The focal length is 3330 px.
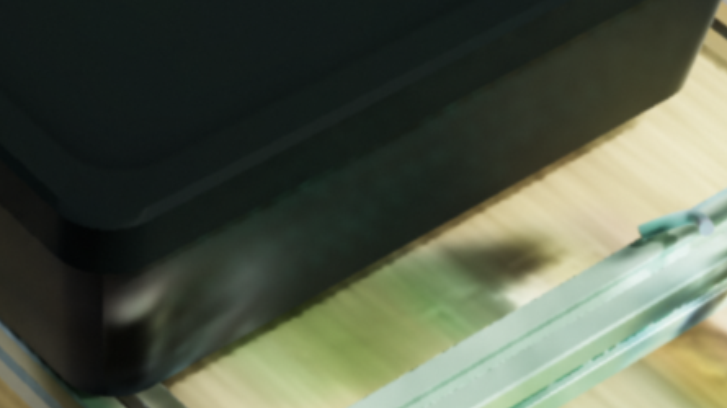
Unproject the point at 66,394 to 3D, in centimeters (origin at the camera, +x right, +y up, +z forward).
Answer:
(-14.5, -9.3, 162.7)

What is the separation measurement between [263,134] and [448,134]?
147mm

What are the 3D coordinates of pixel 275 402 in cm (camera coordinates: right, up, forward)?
(-4.5, -10.0, 168.1)

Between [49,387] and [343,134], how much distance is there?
0.666 ft

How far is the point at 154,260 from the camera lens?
1.523m

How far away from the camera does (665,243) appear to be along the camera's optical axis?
1.722 m

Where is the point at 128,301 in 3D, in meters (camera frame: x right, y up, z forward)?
(-0.110, -0.045, 1.558)

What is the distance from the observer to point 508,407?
1651 millimetres

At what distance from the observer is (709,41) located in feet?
6.220

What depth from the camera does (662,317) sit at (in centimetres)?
172.1

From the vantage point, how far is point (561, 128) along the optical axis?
1.745 meters

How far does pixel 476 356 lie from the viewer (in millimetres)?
1656

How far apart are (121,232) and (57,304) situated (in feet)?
0.312

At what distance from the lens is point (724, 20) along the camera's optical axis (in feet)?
6.158

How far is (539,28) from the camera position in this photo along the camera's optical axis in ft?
5.358
